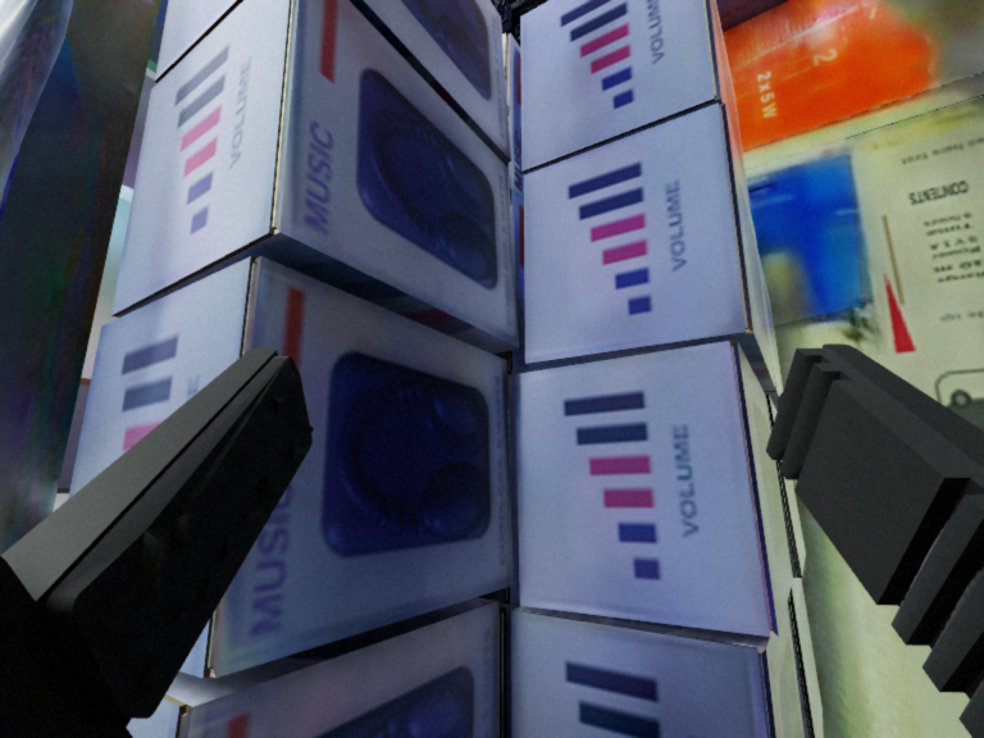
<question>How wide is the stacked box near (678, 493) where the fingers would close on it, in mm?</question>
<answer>About 110 mm.</answer>
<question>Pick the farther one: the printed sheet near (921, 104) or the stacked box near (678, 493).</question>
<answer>The printed sheet.</answer>
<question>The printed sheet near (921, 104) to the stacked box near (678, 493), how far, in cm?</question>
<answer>About 39.9 cm.</answer>
